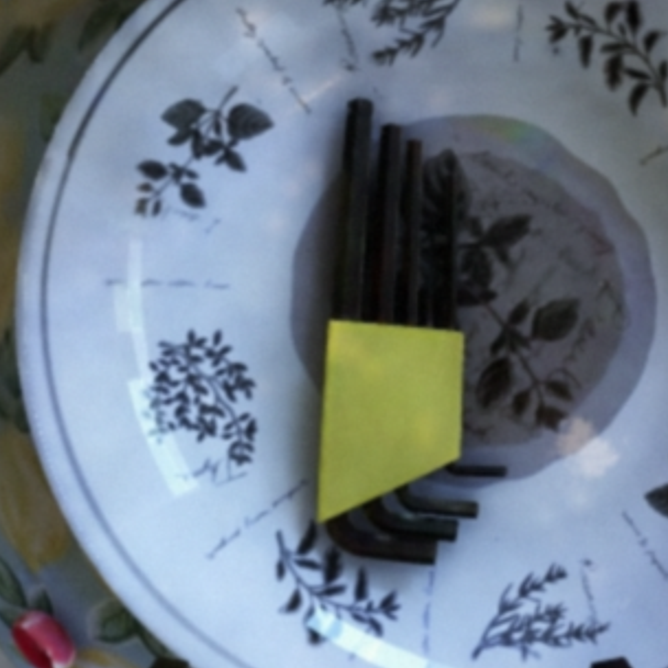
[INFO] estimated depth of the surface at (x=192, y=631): 6.0 in
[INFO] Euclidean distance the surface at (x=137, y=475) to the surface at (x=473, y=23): 8.7 in
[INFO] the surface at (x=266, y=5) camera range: 6.3 in
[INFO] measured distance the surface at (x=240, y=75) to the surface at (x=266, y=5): 1.2 in
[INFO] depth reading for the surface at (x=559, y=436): 7.3 in
